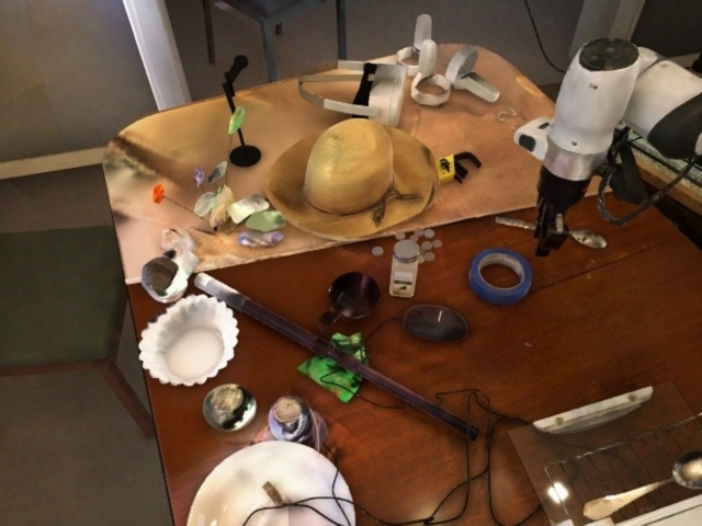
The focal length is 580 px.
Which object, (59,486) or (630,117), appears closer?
(630,117)

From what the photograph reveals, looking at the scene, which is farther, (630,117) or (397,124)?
(397,124)

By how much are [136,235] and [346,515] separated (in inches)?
26.53

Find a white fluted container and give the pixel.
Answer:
(190, 358)

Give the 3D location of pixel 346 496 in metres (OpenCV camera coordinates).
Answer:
(-0.007, 0.316, 0.789)

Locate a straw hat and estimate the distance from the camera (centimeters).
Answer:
(373,178), 108.3 centimeters

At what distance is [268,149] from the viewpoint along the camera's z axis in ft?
4.23

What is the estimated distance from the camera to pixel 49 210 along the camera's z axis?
2.29 m

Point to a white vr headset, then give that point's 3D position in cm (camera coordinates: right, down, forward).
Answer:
(381, 99), at (6.5, -35.5, 126.4)

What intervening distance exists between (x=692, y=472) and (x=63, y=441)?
5.265 ft

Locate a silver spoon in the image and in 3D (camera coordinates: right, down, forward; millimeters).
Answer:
(580,233), at (433, -55, 1099)

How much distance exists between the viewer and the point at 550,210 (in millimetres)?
909

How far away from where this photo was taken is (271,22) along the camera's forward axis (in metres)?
2.41

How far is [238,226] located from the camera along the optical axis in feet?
3.73

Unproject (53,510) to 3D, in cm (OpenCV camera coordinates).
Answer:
(-80.3, 66.7, 157.3)

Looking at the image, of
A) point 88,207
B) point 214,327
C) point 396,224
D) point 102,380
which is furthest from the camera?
point 88,207

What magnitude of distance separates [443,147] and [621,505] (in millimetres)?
797

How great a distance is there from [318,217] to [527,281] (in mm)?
408

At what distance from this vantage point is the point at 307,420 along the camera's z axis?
84.1 cm

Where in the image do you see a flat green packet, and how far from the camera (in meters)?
(316,369), 0.937 meters

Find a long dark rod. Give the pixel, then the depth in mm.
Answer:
(235, 301), 1002 mm

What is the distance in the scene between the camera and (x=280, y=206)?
1.15m

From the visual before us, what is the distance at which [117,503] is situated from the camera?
1.58 m
